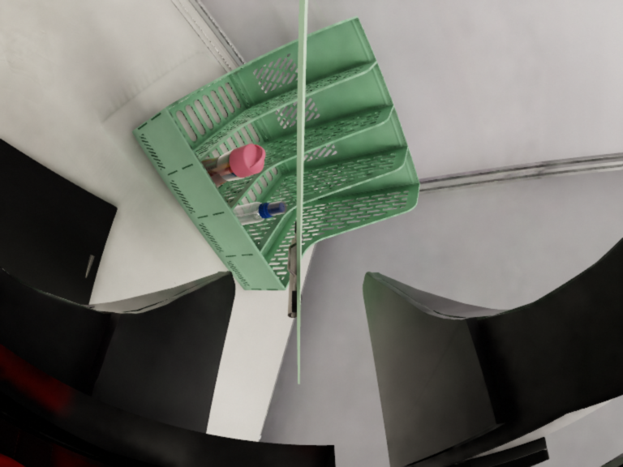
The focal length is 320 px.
Please report how much more distance separates the camera from the green file rack near (250, 266) than from the green clipboard folder near (295, 263). Tell me briefly.
That's about 0.19 m.
Work out how far the spot at (235, 250) is from the camera's viewpoint. Tell me briefly.
The depth is 0.48 m.
What's the z-distance of the spot at (126, 94) from the camera? Tell me briefly.
0.38 m, roughly.
